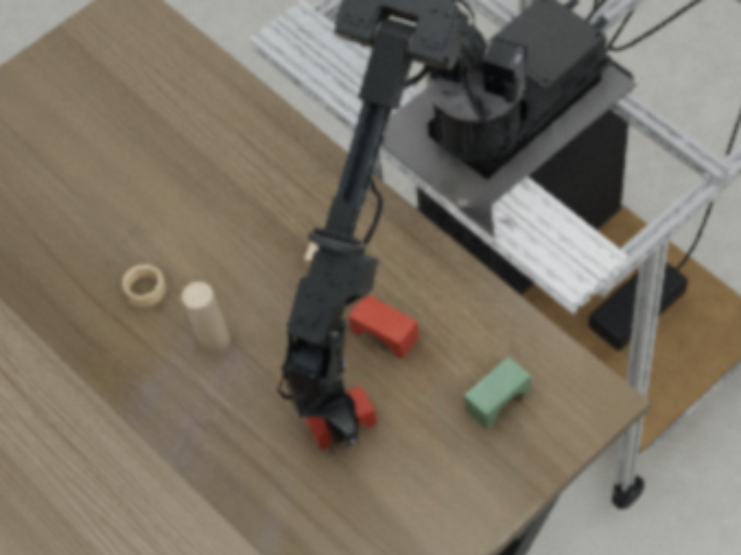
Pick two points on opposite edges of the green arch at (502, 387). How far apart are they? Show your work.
Physical span ≈ 6.5 cm
Edge pixels: (472, 415), (523, 369)
Apparent span = √((523 - 472)² + (415 - 369)²) = 69 px
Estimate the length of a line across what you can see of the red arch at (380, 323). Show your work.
Physical span ≈ 6.6 cm
Edge pixels: (354, 309), (414, 342)
Apparent span = √((414 - 354)² + (342 - 309)²) = 68 px
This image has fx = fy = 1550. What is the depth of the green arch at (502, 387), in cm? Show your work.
Distance = focal length × physical span / apparent span = 1550 × 6.5 / 69 = 146.0 cm
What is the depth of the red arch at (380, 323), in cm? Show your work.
Distance = focal length × physical span / apparent span = 1550 × 6.6 / 68 = 150.4 cm
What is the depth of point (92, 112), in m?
1.684
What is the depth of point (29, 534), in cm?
129.0
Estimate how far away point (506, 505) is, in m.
1.419
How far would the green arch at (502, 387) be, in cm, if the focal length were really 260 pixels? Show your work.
Distance = focal length × physical span / apparent span = 260 × 6.5 / 69 = 24.5 cm
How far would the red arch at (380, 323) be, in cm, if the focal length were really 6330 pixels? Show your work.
Distance = focal length × physical span / apparent span = 6330 × 6.6 / 68 = 614.4 cm
